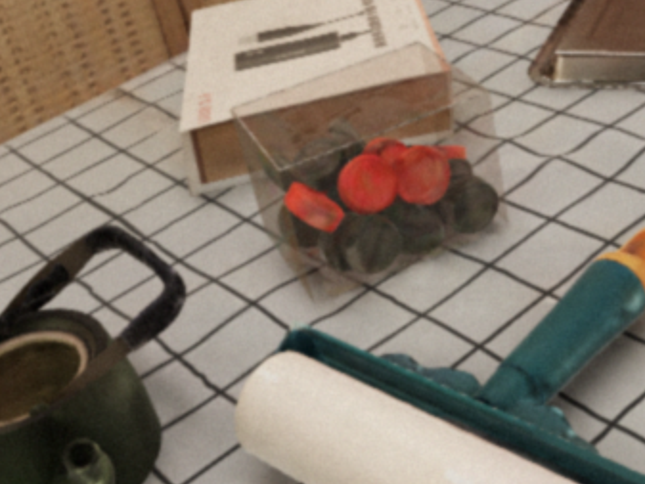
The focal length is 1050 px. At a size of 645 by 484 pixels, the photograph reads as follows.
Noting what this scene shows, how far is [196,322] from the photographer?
535 mm

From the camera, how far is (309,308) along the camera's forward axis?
52.6 centimetres

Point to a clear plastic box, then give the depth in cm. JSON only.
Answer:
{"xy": [372, 134], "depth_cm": 49.5}

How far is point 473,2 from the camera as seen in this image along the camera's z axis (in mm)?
809

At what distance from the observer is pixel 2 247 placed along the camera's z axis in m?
0.648

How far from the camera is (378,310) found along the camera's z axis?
0.514m

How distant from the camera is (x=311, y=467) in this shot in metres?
0.395

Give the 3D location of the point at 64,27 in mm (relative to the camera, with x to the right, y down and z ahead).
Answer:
(-268, -223, 1103)

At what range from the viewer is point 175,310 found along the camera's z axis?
436 mm

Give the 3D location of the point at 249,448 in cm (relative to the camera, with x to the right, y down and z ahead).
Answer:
(-2.9, 8.2, 42.5)

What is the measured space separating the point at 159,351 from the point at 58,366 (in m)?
0.052

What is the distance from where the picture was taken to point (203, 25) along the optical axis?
754 millimetres

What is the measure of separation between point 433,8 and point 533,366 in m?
0.461

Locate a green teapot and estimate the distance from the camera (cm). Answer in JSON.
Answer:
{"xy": [33, 429], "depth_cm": 41.3}
